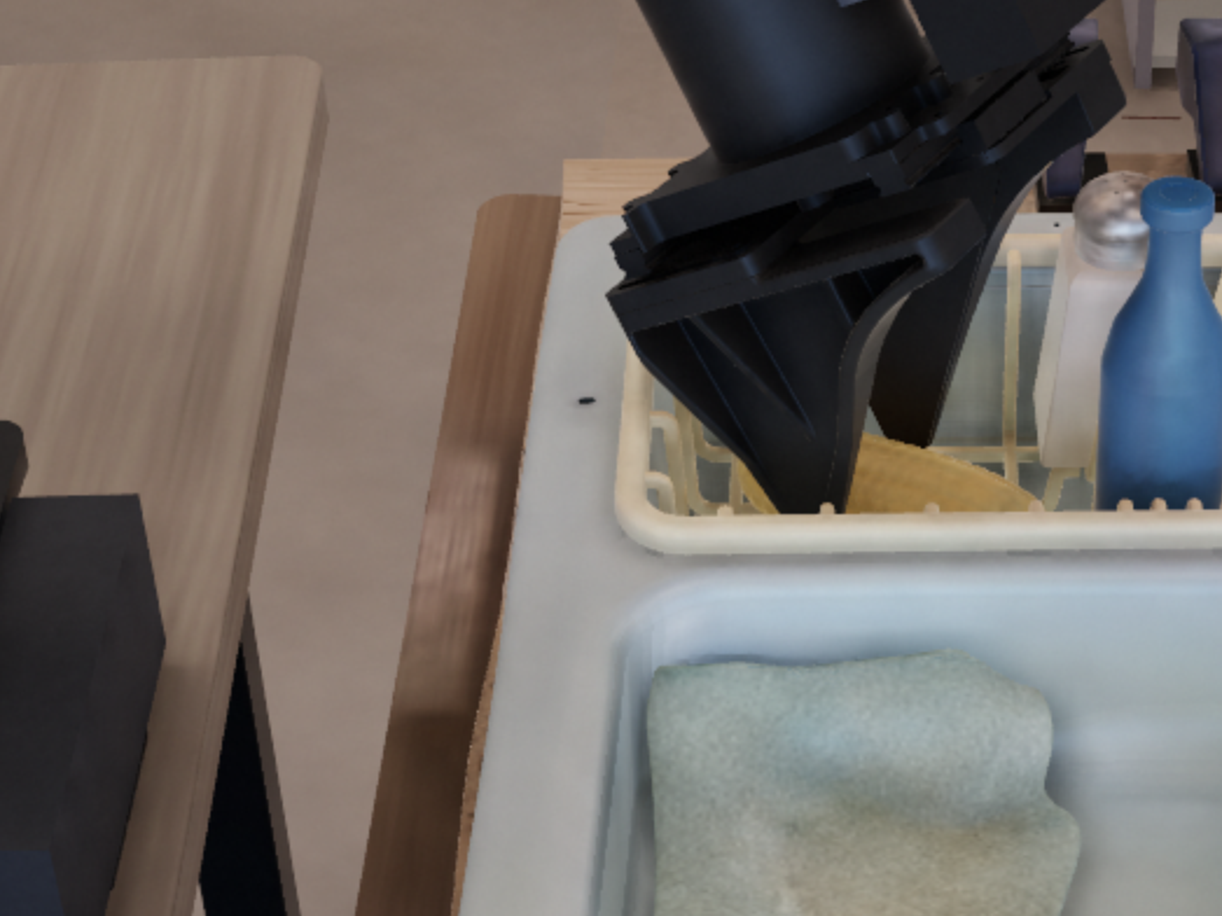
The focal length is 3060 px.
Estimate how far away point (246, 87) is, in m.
1.14
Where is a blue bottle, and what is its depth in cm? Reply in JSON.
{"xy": [1174, 311], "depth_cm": 72.0}
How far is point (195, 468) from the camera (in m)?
0.95
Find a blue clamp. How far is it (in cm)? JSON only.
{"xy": [1195, 66], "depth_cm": 99.7}
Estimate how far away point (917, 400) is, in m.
0.80
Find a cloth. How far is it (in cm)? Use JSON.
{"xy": [795, 805], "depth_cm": 72.7}
